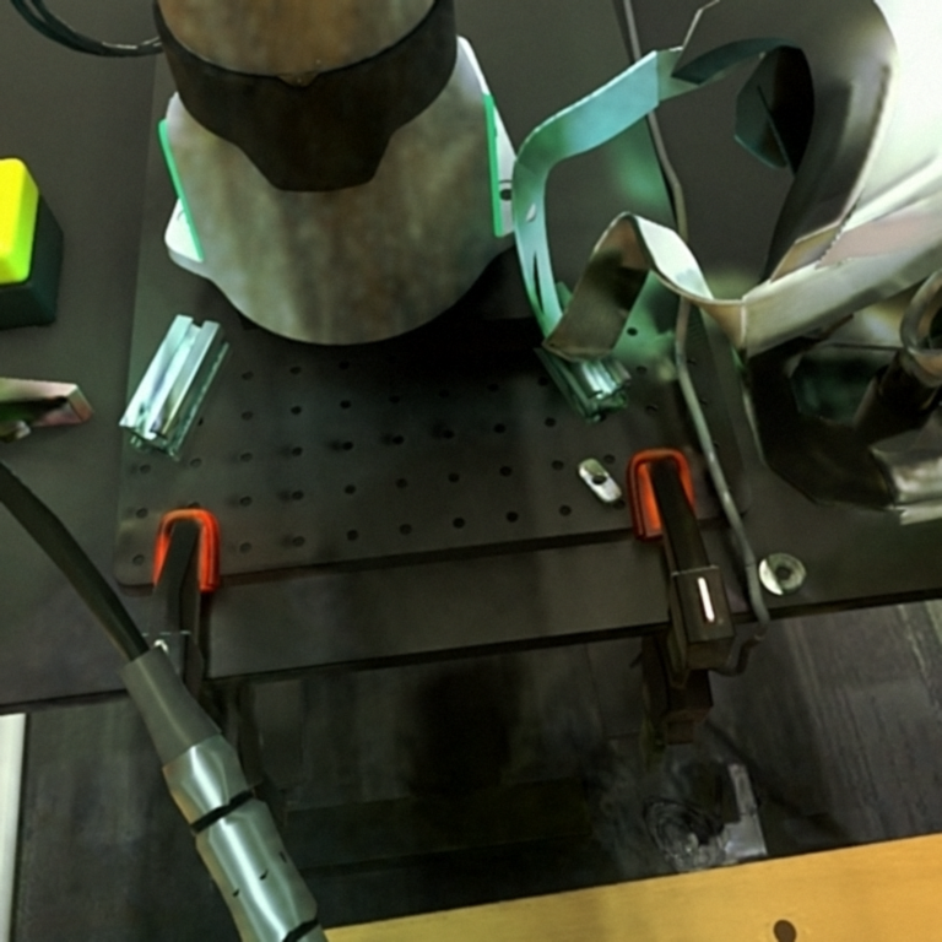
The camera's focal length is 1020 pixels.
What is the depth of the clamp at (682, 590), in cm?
51.5
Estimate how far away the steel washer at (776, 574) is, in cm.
46.6
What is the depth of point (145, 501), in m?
0.501
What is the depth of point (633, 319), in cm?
54.2
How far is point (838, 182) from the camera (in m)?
0.346
